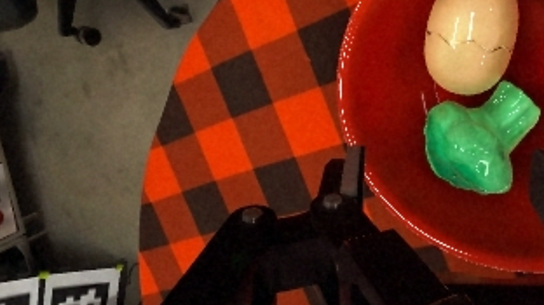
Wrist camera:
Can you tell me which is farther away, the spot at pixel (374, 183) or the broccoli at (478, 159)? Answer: the spot at pixel (374, 183)
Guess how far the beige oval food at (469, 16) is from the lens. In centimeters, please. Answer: 17.9 cm
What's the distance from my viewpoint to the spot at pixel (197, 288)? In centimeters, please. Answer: 9.6 cm
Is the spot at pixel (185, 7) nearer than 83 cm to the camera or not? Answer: no
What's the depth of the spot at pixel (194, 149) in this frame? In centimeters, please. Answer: 38.1 cm
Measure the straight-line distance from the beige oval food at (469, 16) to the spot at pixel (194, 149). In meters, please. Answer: 0.254 m
